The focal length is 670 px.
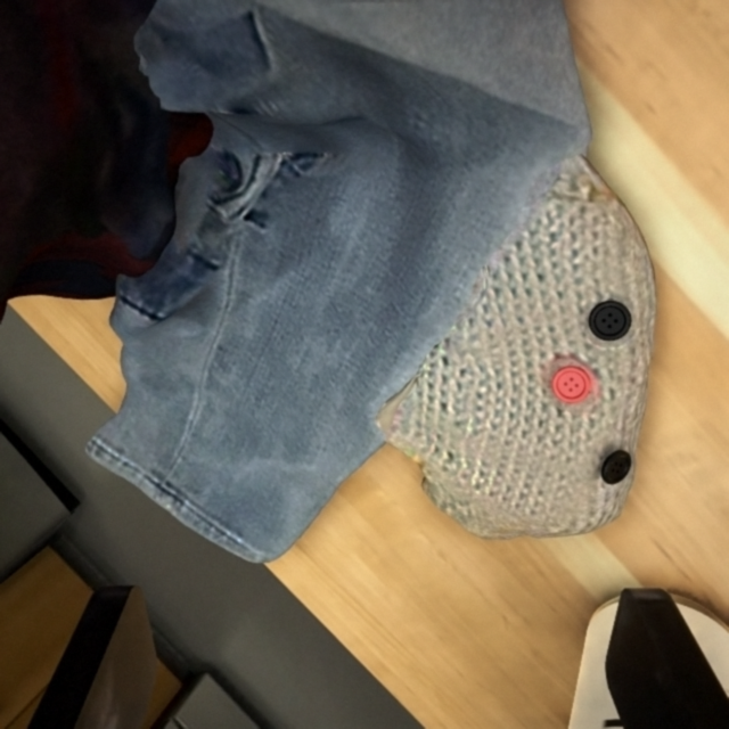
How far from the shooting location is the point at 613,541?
32.3 cm

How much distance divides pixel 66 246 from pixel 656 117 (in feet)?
0.70

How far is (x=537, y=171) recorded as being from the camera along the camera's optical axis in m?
0.24

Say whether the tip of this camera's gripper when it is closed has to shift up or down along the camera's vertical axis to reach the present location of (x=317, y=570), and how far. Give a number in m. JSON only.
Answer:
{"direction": "down", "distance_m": 0.090}

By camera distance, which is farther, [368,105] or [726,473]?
[726,473]

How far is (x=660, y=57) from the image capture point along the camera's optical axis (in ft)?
0.75

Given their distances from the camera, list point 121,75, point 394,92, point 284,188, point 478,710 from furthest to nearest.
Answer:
1. point 478,710
2. point 284,188
3. point 394,92
4. point 121,75

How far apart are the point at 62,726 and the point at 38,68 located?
0.15 meters

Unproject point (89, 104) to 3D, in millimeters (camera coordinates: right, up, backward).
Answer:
(-75, 71, -182)

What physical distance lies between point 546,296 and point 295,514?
0.659 feet

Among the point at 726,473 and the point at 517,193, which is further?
the point at 726,473

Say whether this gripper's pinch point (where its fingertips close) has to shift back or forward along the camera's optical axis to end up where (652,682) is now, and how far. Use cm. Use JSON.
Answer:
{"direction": "back", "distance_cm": 2.3}

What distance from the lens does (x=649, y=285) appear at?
254 mm

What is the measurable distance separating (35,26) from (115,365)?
278 mm

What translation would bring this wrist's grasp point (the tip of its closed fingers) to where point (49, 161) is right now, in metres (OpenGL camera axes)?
(-0.089, 0.095, -0.064)

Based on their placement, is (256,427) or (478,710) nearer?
(256,427)

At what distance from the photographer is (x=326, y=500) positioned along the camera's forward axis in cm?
36.9

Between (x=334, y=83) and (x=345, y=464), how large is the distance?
7.33 inches

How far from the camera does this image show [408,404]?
0.993 feet

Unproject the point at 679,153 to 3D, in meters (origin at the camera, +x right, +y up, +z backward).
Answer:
(0.112, 0.075, -0.238)

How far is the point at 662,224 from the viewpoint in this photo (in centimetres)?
25.1

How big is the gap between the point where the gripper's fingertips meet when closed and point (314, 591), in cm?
33.1

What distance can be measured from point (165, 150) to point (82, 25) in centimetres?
6.0

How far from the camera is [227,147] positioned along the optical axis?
0.25 meters

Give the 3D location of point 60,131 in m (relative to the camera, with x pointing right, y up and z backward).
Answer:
(-0.081, 0.062, -0.180)

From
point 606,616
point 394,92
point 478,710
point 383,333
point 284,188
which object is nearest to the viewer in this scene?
point 394,92

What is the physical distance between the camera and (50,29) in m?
0.16
